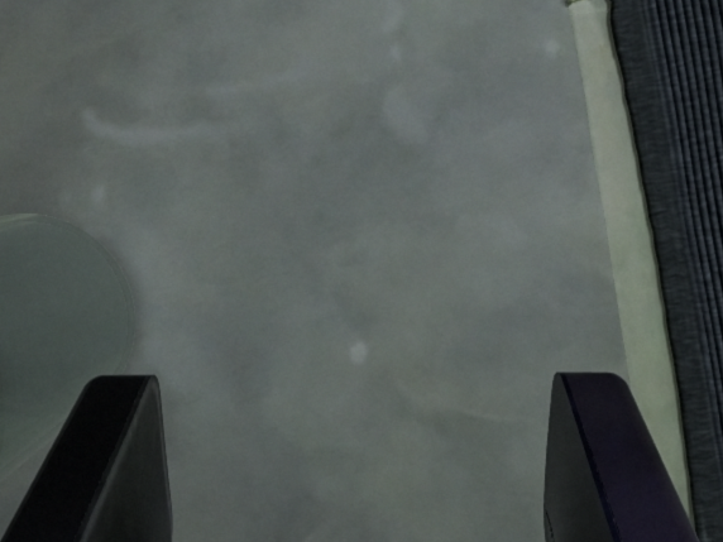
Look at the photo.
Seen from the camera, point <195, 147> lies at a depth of 31.8 centimeters.
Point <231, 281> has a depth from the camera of 32.4 centimeters.
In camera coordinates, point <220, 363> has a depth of 32.9 centimeters.
